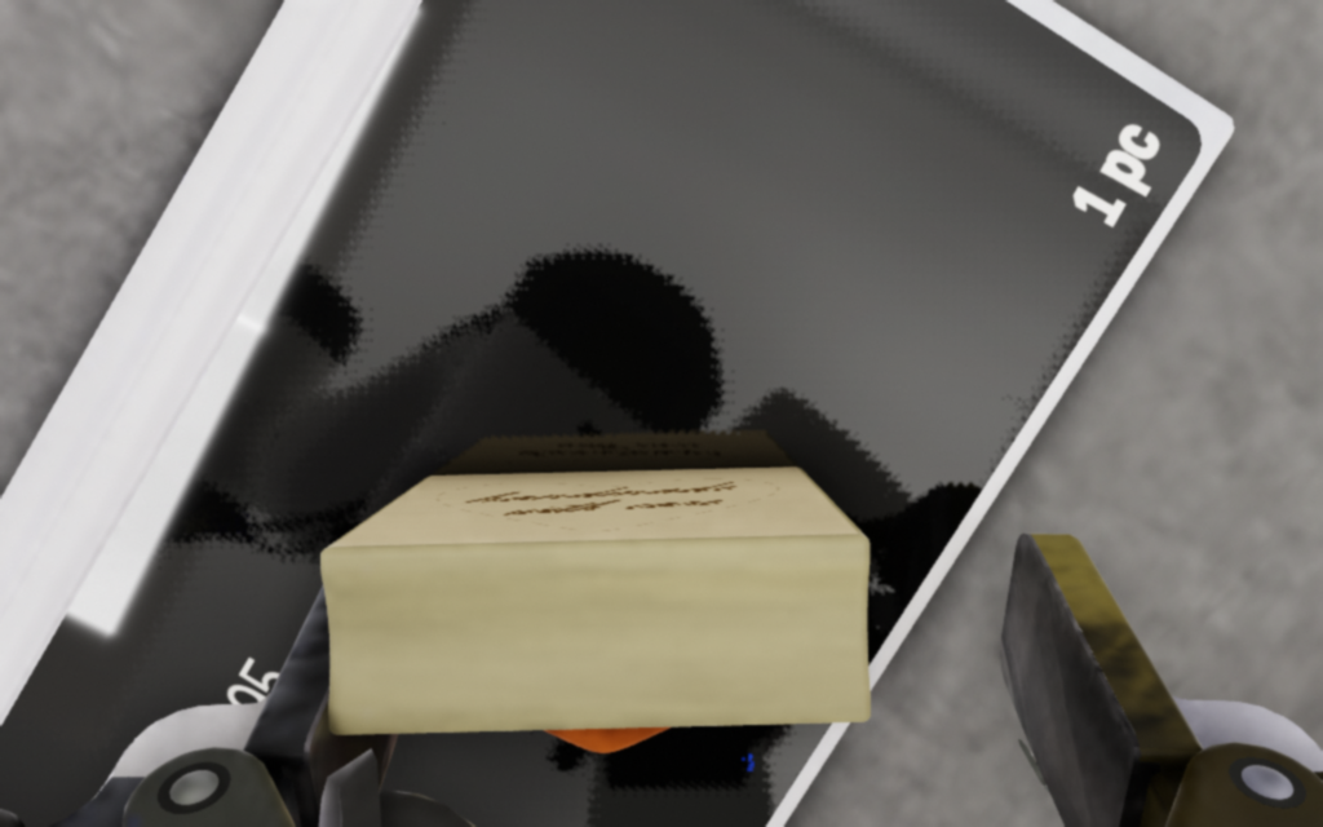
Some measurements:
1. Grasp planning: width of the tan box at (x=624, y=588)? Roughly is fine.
about 0.05 meters
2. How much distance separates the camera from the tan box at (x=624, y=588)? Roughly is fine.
about 0.10 meters
